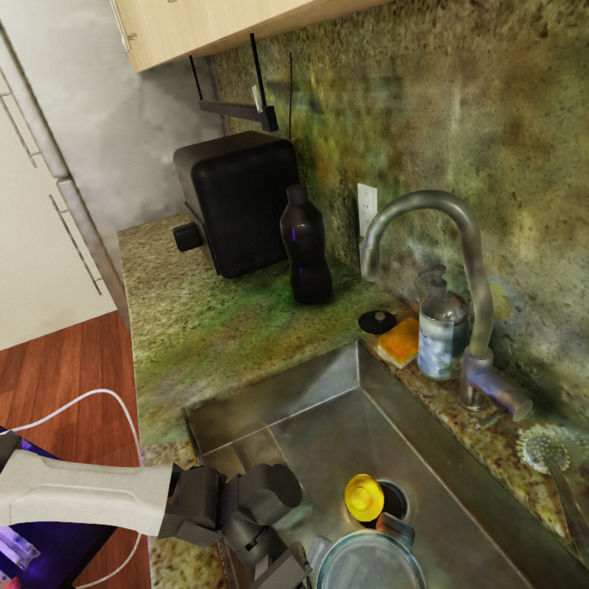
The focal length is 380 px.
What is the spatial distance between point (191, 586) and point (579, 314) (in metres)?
0.608

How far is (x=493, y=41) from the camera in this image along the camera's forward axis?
1.591 feet

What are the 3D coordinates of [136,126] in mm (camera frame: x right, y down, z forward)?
(-643, -684, 1567)

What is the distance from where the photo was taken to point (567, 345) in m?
0.543

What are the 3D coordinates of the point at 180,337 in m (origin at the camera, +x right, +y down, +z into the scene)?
(-0.275, 0.103, 0.928)

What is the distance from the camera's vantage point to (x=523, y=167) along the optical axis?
508mm

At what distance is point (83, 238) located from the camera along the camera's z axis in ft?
5.460

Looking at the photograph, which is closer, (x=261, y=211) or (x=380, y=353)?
(x=380, y=353)

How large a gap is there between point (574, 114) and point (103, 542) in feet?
3.092

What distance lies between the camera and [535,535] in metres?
0.500

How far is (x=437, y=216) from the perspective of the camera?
2.265 feet

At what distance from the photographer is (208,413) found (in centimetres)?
76.9

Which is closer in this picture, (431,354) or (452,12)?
(452,12)

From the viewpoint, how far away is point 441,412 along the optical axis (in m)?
0.630

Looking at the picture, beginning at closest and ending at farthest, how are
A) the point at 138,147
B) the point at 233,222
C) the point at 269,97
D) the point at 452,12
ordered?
the point at 452,12
the point at 233,222
the point at 269,97
the point at 138,147

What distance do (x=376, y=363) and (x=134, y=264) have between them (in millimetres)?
953

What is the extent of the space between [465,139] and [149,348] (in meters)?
0.776
